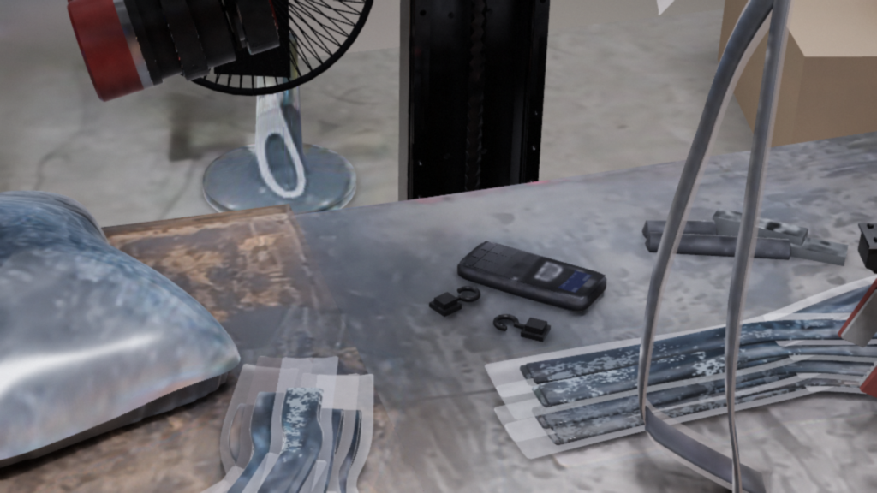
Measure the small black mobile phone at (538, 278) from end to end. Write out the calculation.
Physical span ≈ 11.5 cm
Opposite edges: (464, 257), (599, 295)
Apparent span = √((599 - 464)² + (295 - 257)²) = 140 px
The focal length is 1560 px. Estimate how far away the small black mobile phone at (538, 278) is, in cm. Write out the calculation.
Depth = focal length × physical span / apparent span = 1560 × 11.5 / 140 = 128.1 cm
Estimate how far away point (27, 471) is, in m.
1.037
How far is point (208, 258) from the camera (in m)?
1.259
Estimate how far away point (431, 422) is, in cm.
109.2
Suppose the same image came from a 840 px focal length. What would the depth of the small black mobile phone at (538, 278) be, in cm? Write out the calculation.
Depth = focal length × physical span / apparent span = 840 × 11.5 / 140 = 69.0 cm
